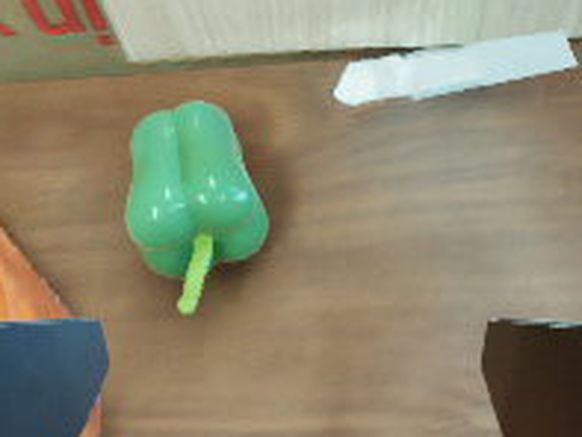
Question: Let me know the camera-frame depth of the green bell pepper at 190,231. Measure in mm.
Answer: 193 mm

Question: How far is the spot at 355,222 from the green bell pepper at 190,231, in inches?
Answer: 2.5 in

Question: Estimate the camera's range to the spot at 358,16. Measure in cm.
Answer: 24.1 cm

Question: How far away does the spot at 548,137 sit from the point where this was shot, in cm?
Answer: 22.4 cm

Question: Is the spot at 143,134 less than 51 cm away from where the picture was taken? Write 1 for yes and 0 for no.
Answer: 1

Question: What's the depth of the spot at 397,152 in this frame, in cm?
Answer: 23.1 cm

